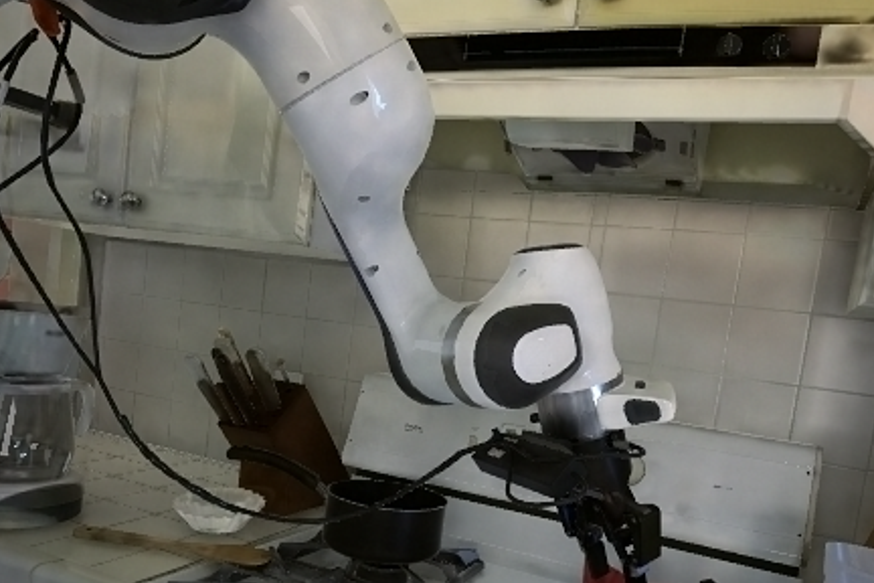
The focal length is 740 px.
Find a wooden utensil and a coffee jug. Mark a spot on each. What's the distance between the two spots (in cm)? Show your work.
Wooden utensil: at (239, 557), depth ≈ 103.9 cm
Coffee jug: at (7, 440), depth ≈ 105.0 cm
Gap in the image plane ≈ 37.0 cm
Depth gap = 105.0 − 103.9 = 1.1 cm
Distance = √(gap in the image plane² + depth gap²) = √(37.0² + 1.1²) = 37.0 cm
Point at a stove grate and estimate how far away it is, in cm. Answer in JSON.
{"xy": [454, 555], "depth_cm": 120.8}
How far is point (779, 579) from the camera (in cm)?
106.9
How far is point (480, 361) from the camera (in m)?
0.606
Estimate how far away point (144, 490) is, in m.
1.319
